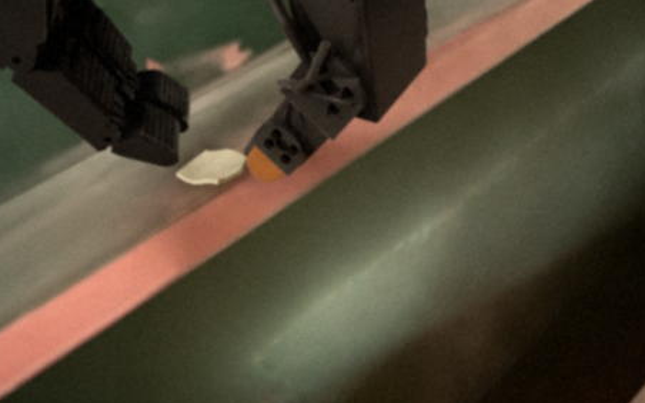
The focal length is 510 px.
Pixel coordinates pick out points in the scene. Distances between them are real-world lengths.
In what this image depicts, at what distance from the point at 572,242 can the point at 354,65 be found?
0.685 meters

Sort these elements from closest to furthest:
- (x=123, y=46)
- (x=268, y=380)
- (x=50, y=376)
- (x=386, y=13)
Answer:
(x=386, y=13)
(x=123, y=46)
(x=50, y=376)
(x=268, y=380)

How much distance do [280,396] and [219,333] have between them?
0.362ft

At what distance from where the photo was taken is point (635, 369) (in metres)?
0.697

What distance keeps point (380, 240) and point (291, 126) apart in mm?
320

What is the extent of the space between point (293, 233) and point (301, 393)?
0.572 ft

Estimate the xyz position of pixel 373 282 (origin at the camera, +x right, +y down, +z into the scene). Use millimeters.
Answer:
(49, 79, 505)

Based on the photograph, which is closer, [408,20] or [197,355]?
[408,20]

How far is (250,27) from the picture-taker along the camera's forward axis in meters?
0.342

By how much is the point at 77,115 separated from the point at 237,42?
14.7cm

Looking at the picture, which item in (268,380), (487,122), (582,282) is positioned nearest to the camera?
(268,380)

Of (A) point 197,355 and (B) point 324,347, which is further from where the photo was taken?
(B) point 324,347

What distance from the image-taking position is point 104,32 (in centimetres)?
23.4

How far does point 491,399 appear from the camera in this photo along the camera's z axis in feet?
2.354

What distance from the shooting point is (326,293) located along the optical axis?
0.471 metres

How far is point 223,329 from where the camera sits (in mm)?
414

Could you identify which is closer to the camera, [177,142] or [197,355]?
[177,142]

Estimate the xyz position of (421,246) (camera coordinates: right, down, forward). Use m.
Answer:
(0.101, 0.046, 0.531)

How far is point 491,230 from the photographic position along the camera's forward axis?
0.598 metres

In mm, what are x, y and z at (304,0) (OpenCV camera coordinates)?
(-5, -53, 136)

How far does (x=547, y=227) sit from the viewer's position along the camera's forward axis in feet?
2.206

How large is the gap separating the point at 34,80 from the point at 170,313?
0.221m

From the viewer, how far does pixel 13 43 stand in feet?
0.612
